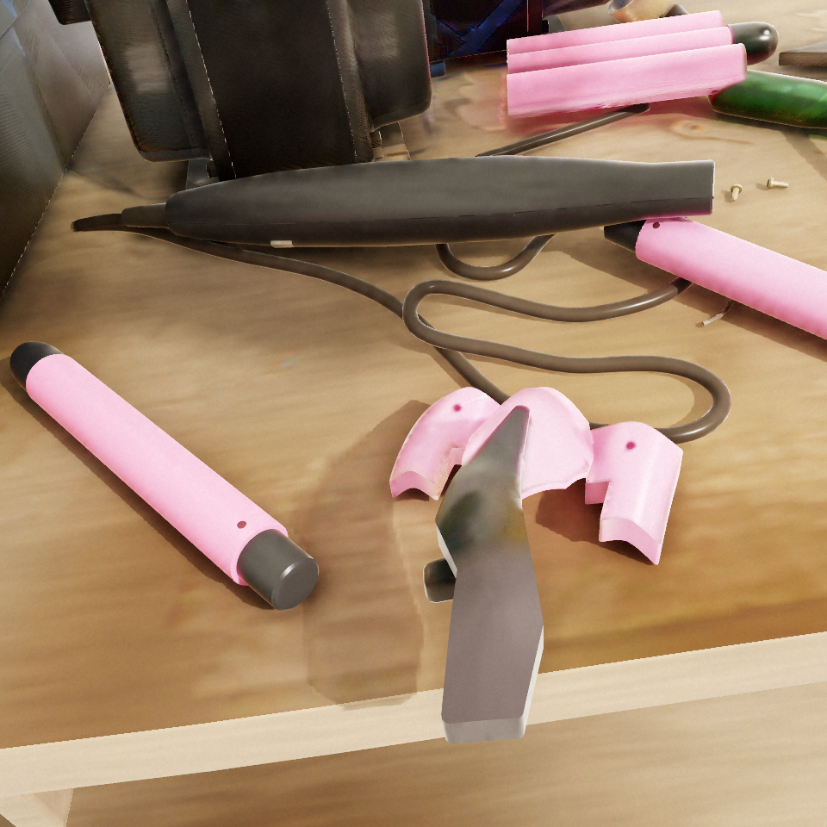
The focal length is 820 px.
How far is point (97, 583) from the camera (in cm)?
23.0
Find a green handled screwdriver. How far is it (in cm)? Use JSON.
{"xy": [755, 95], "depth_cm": 36.0}
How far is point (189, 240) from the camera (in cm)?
34.8
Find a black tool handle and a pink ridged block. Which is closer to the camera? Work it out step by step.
Black tool handle: at (558, 200), depth: about 28.2 cm
Pink ridged block: at (612, 74), depth: about 37.3 cm
Compare the depths: 28.2 < 37.3
Answer: black tool handle
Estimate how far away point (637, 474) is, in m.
0.212
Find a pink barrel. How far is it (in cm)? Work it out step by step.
Location: (178, 472)
Edges: (141, 497), (182, 446)
Span in the image = sqrt((182 - 141)^2 + (497 - 446)^2) = 65 px
Real span: about 1.9 cm
Distance = focal length * real span / span in the image = 820 * 1.9 / 65 = 24.0 cm
